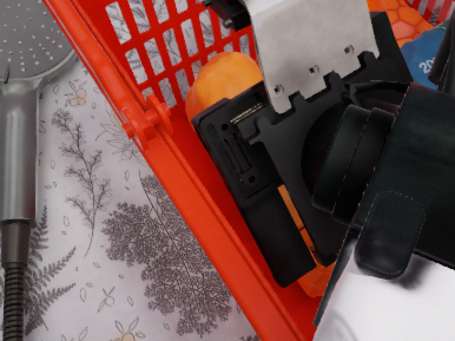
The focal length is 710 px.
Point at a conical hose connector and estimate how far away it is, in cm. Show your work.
Location: (14, 250)
Edges: (15, 224), (15, 267)
Apparent size = 267 - 224 = 43 px
Actual size ≈ 3.2 cm
Distance from the camera = focal length * actual size / apparent size = 710 * 3.2 / 43 = 52.8 cm
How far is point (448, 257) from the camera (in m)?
0.15
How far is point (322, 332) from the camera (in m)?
0.16
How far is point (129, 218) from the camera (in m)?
0.55
